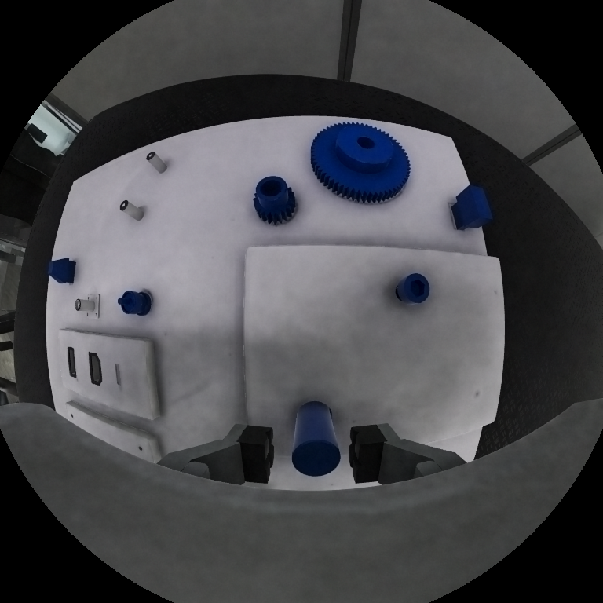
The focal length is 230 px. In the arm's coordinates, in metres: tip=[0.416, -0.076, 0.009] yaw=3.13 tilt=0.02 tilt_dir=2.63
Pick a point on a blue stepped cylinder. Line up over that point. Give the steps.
Blue stepped cylinder: at (129, 297)
Spot straight below the gripper: (310, 413)
Error right in the image ≈ -0.105 m
Error up in the image ≈ 0.061 m
Image right, in the arm's axes = (cos(yaw), sin(yaw)) = (cos(3.13), sin(3.13)) = (-1.000, 0.012)
Image up, in the arm's axes = (-sin(yaw), cos(yaw)) = (-0.012, -1.000)
Move = error right × image right + error up × image up = -0.105 × (-1.000, 0.012) + 0.061 × (-0.012, -1.000) = (0.104, -0.062) m
Goal = tip + move = (0.416, -0.076) + (0.104, -0.062) = (0.520, -0.138) m
Length of the move = √(0.104² + (-0.062)²) = 0.121 m
Lined up before the move (within 0.02 m)? 0.121 ≥ 0.02, so no
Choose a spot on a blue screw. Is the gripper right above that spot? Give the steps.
Blue screw: at (415, 291)
Spot straight below the gripper: (310, 413)
Error right in the image ≈ 0.045 m
Error up in the image ≈ 0.062 m
Image right, in the arm's axes = (cos(yaw), sin(yaw)) = (cos(3.13), sin(3.13)) = (-1.000, 0.012)
Image up, in the arm's axes = (-sin(yaw), cos(yaw)) = (-0.012, -1.000)
Move = error right × image right + error up × image up = 0.045 × (-1.000, 0.012) + 0.062 × (-0.012, -1.000) = (-0.046, -0.061) m
Goal = tip + move = (0.416, -0.076) + (-0.046, -0.061) = (0.370, -0.137) m
Length of the move = √((-0.046)² + (-0.061)²) = 0.076 m
Lined up (within 0.02 m)? 0.076 ≥ 0.02, so no
